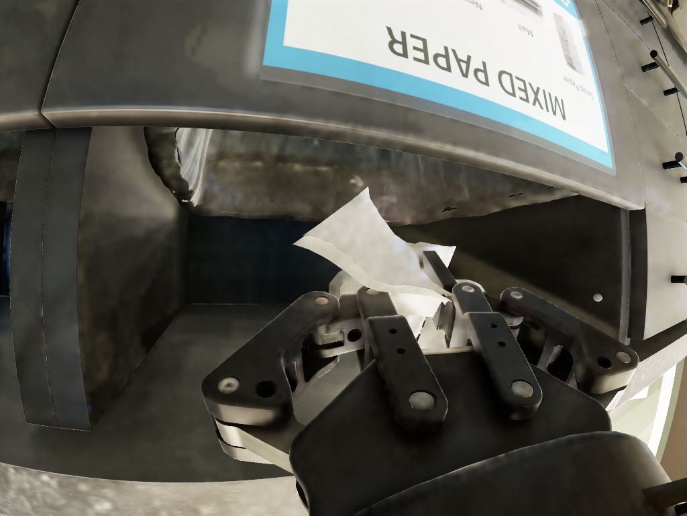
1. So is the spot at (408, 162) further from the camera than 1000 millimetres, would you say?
no
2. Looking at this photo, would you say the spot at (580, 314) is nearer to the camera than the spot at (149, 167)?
no
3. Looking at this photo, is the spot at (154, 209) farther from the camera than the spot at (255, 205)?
no
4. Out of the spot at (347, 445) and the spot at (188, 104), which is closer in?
the spot at (347, 445)
